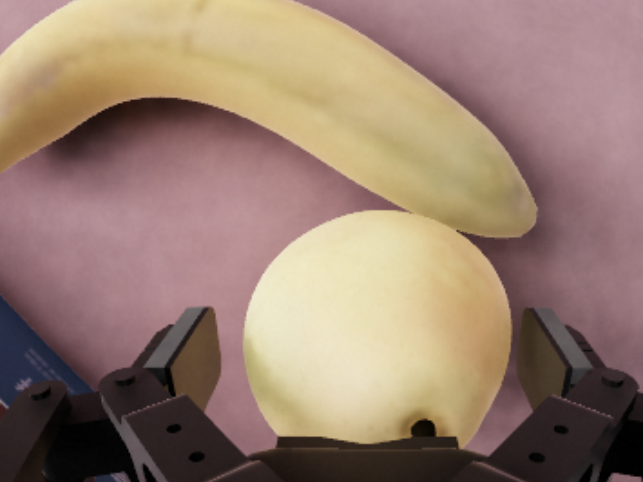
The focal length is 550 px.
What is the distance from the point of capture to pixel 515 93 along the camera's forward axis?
0.553ft

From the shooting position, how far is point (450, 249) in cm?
13.2

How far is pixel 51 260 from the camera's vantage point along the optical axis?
0.198 m

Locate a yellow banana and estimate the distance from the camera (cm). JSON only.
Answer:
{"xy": [100, 46], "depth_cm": 14.1}

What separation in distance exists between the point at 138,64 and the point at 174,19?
0.64 inches

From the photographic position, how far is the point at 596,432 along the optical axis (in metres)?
0.074

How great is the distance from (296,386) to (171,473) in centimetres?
5.5

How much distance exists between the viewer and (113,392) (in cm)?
10.2

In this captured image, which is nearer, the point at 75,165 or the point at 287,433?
the point at 287,433

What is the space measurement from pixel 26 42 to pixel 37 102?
0.065ft

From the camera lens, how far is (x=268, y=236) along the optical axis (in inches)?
7.38

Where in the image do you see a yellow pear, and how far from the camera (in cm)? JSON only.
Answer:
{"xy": [413, 292], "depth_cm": 12.0}

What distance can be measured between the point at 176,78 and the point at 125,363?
115 mm

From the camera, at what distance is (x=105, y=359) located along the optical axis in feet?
0.673

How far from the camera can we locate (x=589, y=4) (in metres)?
0.157

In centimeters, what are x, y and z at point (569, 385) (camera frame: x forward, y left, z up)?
(10.6, -5.4, -3.0)

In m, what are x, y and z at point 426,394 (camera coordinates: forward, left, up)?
(0.109, -0.022, -0.032)
